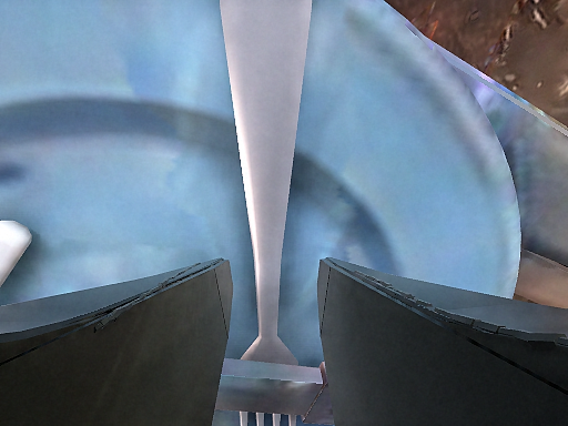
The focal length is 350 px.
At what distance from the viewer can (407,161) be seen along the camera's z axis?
7.7cm

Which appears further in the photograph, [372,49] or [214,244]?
[214,244]

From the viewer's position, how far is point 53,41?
0.194 feet

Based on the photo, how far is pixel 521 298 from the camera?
5.22 inches

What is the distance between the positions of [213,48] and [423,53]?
0.037 m

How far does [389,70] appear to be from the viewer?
65 millimetres

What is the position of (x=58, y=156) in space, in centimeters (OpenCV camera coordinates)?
(-5.1, -1.3, 8.0)

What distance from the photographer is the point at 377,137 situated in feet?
0.240

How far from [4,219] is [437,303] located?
10.0 cm

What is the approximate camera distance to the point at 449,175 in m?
0.079

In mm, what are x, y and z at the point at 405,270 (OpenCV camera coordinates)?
(33, 16, 97)

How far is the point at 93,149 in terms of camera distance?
7.9 cm

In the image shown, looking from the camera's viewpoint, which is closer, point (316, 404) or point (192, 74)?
point (192, 74)

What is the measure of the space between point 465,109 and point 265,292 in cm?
6.8

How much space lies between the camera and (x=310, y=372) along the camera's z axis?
0.114 meters

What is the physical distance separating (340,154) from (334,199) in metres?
0.014

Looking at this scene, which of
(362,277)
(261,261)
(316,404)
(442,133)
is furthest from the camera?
(316,404)
